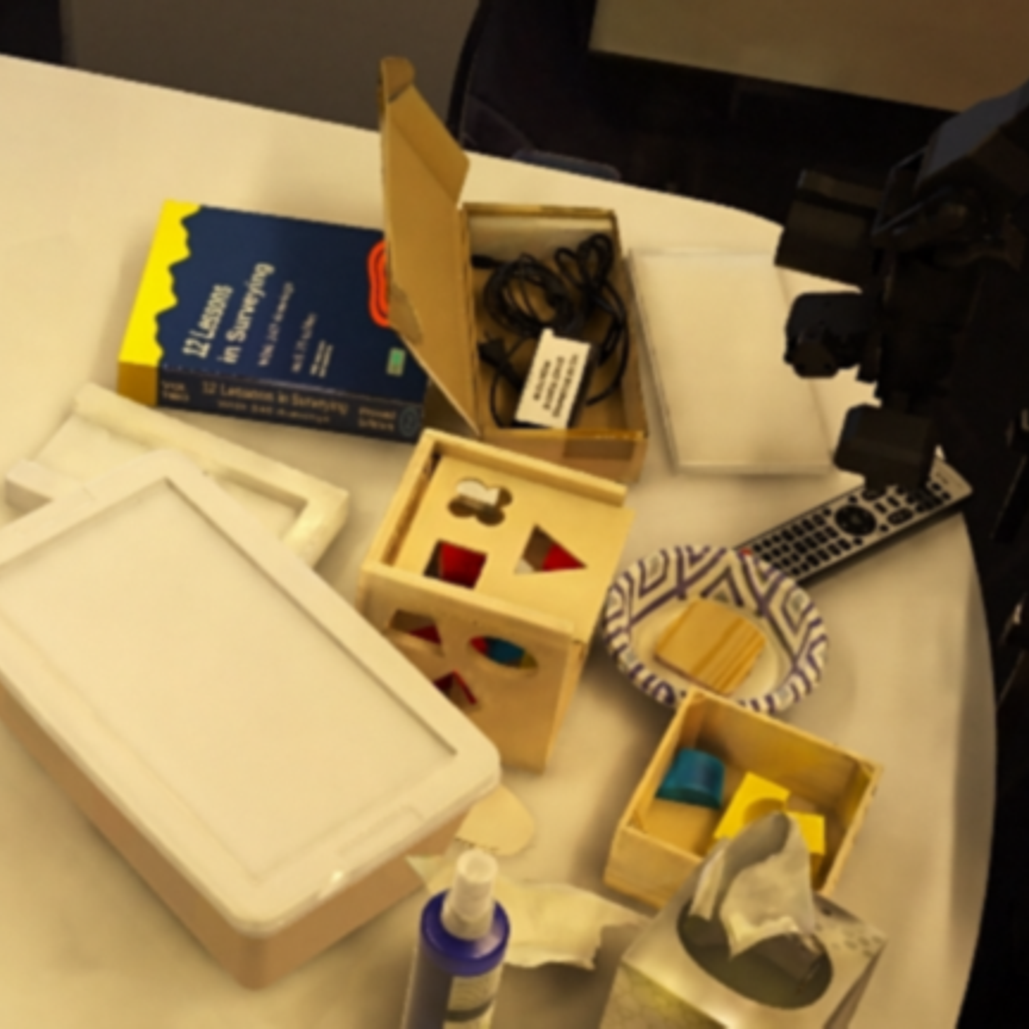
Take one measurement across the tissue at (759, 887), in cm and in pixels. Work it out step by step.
True span ~ 6.6 cm
Endpoints: (693, 899), (809, 879)
Span in pixels = sqrt((809 - 693)**2 + (899 - 879)**2) = 118 px
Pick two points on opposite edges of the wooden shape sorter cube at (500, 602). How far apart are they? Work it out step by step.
True span ~ 15.2 cm
Endpoints: (364, 556), (595, 635)
Span in pixels = sqrt((595 - 364)**2 + (635 - 556)**2) = 244 px
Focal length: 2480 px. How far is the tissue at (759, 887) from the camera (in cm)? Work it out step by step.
Depth = focal length * true span / span in pixels = 2480 * 6.6 / 118 = 138.7 cm
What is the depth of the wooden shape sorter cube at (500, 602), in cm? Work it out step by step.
Depth = focal length * true span / span in pixels = 2480 * 15.2 / 244 = 154.5 cm
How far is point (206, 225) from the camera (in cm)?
192.1
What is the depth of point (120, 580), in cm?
157.2
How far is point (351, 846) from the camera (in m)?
1.434
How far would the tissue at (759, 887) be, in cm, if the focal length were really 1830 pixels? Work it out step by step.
Depth = focal length * true span / span in pixels = 1830 * 6.6 / 118 = 102.4 cm
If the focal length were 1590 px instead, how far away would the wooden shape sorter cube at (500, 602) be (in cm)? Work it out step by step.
Depth = focal length * true span / span in pixels = 1590 * 15.2 / 244 = 99.0 cm
